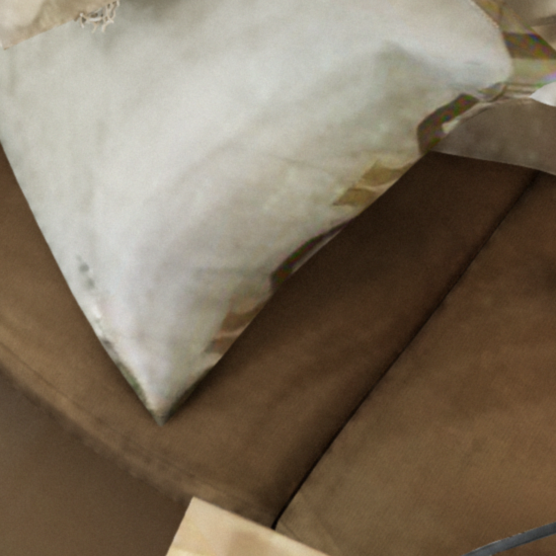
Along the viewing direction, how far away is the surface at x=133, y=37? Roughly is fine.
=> Looks like 103 centimetres.
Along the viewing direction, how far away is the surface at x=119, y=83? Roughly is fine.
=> 104 centimetres from the camera.
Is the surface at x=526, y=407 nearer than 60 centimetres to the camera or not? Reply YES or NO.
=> NO
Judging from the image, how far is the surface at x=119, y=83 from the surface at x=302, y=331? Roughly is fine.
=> ~28 centimetres
